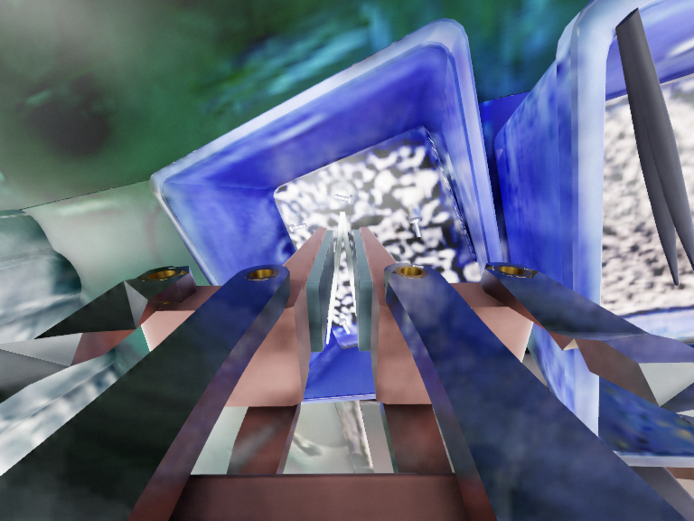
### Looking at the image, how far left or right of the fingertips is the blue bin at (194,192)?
Left: 6.8 cm.

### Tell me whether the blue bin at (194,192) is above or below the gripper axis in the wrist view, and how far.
Up: 2.6 cm.

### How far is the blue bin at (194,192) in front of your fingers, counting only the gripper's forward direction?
0.7 cm.

